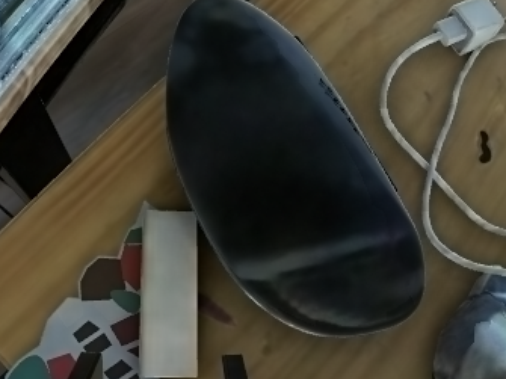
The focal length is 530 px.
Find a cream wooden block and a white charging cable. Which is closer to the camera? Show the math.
Cream wooden block: pixel (171, 334), depth ≈ 21.4 cm
White charging cable: pixel (443, 30), depth ≈ 27.9 cm
Comparison: 21.4 < 27.9
Closer to the camera: cream wooden block
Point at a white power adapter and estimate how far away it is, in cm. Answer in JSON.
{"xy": [479, 23], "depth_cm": 27.7}
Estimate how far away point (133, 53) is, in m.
1.415
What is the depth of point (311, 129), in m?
0.205
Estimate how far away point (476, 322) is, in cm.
20.4
